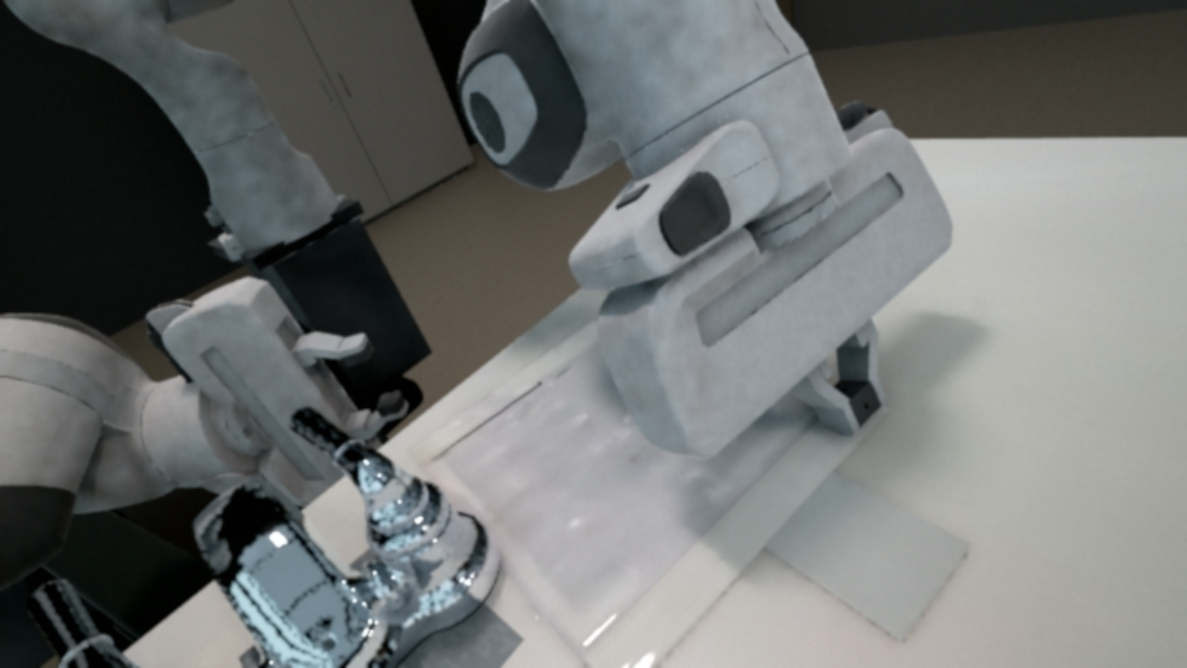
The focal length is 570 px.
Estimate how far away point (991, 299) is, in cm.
33.5
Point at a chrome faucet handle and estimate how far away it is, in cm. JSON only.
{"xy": [413, 507], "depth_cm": 23.9}
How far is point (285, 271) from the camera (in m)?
0.784
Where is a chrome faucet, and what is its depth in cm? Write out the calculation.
Location: (282, 600)
Opposite edges: (207, 563), (477, 610)
Size in pixels = √((477 - 207)² + (610 - 563)²) = 274 px
True size ≈ 11.7 cm
Depth = focal length × true size / size in pixels = 570 × 11.7 / 274 = 24.3 cm
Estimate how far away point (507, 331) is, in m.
1.812
